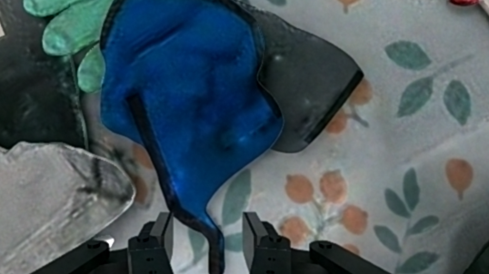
tell me up or down in the wrist image to point at pixel 373,259
a) down
b) up
-> a
Ignoring left-right and up-down, how far ahead of the fingers along the tool axis is the white glove @ 21,234?
a) 2.3in
b) 4.8in
-> a
gripper pushed 4in where it points... still short of pixel 373,259?
a) No
b) Yes
-> a
Is the white glove @ 21,234 leftwards compared to the claw?
a) No
b) Yes
-> b
State the lateral offset of pixel 373,259 with respect to the gripper tips.
a) left 4.9in
b) right 4.9in
-> b
